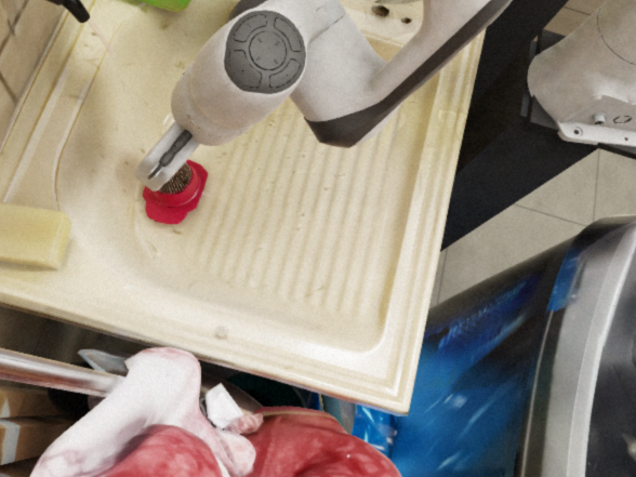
In this image, the depth of the yellow soap bar at column 44, row 247 is roughly 25 inches.
Of the pair point column 176, row 368 and point column 22, row 368, the one farther out is point column 176, row 368.
Along the camera's viewing axis, point column 373, row 428 is 48 inches out.
Of point column 632, row 441 and point column 186, row 474, the one nearer the lens is point column 186, row 474.
The depth of point column 26, row 216 is 25 inches.
